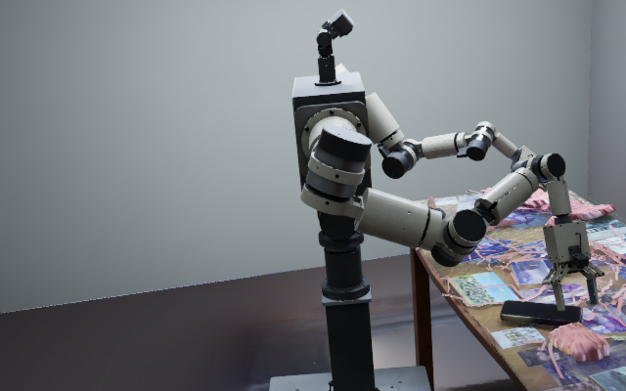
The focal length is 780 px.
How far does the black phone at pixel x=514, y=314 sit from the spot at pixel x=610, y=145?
Estimated: 2.40 m.
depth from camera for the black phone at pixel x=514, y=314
Estimated at 1.80 m.
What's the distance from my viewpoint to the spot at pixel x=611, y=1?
The depth is 3.72 m.
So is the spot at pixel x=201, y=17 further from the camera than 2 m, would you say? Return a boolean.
true
